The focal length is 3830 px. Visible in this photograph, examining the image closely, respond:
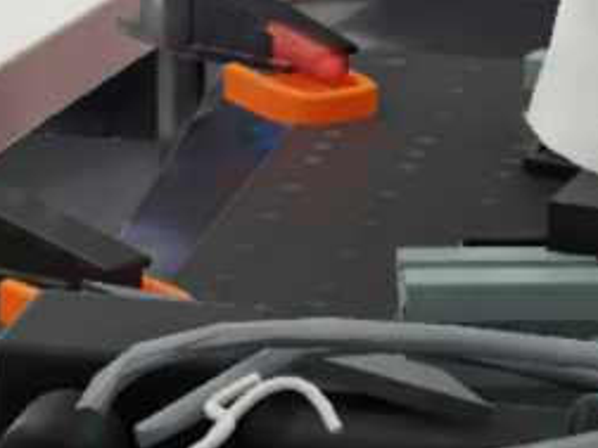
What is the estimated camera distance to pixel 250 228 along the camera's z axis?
0.95m

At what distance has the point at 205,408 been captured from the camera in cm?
72.8

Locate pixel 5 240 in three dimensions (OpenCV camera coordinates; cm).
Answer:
(-6.8, 0.4, 88.5)

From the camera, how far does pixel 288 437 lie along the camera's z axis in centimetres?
78.3

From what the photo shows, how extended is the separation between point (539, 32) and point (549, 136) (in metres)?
0.30

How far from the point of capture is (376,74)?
1.08 meters

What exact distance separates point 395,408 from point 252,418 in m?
0.03

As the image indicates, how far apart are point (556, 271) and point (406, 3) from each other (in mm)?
388

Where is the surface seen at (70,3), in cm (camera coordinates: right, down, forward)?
(-7.3, -7.1, 122.6)

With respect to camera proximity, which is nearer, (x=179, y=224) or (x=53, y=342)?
(x=53, y=342)

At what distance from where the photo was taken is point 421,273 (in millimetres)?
833

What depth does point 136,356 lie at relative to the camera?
0.74 m

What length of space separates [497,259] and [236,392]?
13.0cm

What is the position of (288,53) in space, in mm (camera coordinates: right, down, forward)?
(-3, -47, 1056)

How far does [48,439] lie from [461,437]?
0.279 feet

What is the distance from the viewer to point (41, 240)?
0.87m

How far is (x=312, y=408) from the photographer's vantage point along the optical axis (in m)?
0.80

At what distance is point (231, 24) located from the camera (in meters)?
1.08

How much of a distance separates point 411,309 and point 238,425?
6.5 centimetres
